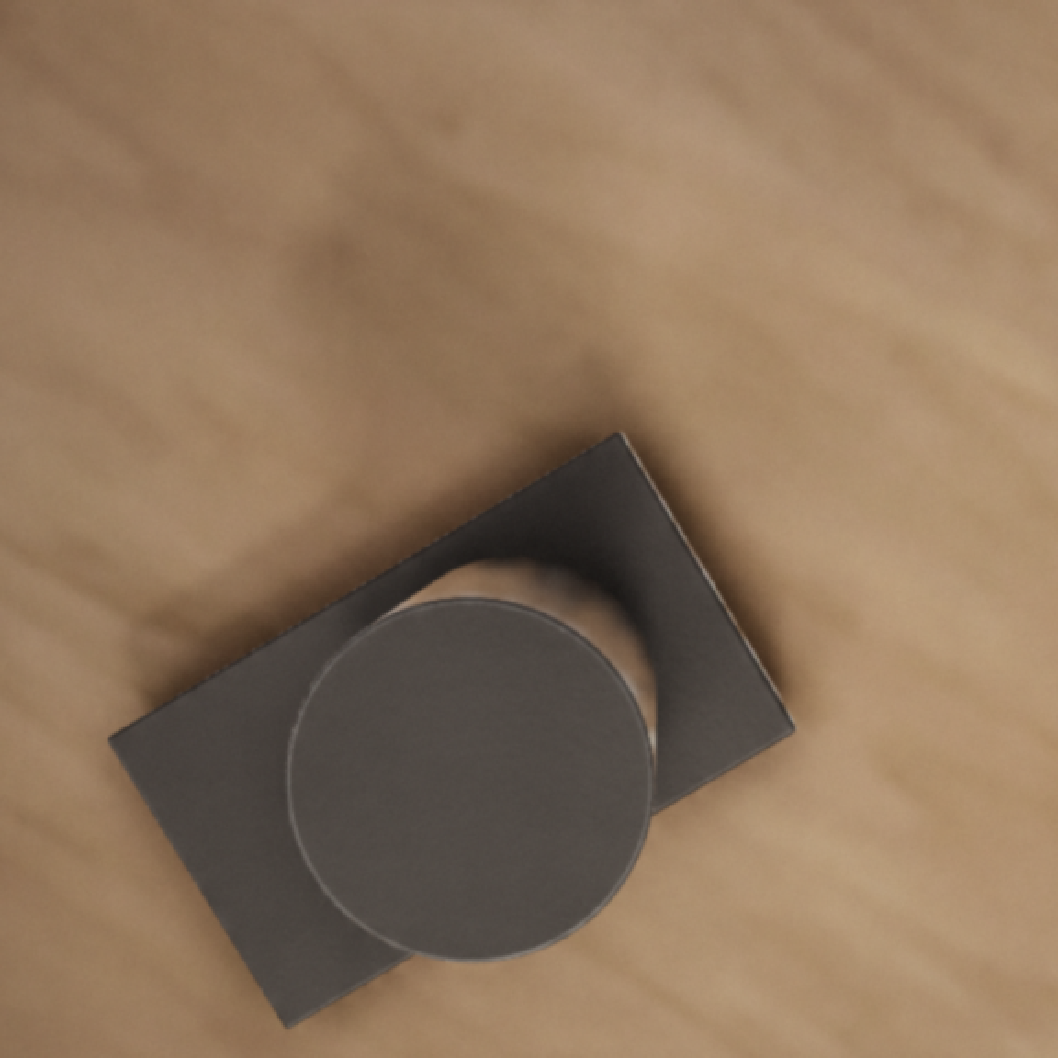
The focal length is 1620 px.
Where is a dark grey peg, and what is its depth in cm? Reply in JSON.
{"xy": [392, 717], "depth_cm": 15.6}
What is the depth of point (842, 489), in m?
0.222
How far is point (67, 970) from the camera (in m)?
0.228
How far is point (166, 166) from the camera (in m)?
0.221
